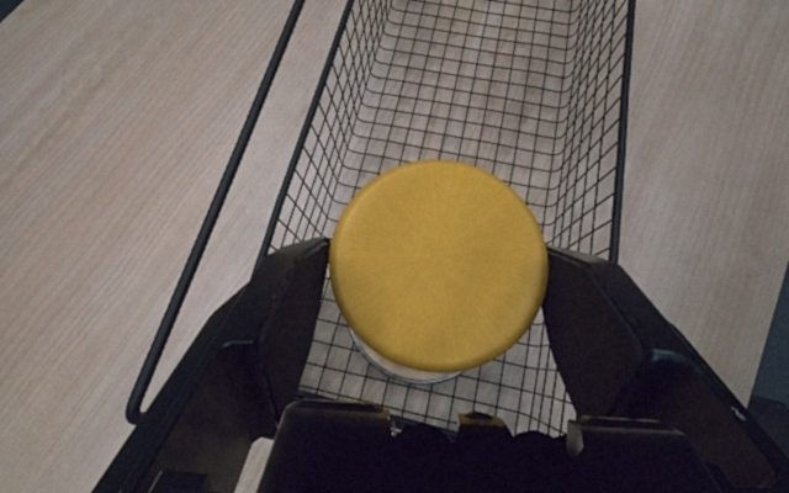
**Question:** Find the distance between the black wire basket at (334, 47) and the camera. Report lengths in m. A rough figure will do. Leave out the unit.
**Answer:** 0.19

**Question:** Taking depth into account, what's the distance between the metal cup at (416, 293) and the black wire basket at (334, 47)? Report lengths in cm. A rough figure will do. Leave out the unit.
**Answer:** 16

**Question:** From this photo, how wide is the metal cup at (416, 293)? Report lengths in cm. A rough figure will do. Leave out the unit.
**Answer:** 6

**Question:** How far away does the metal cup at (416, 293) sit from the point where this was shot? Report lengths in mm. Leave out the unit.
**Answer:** 93

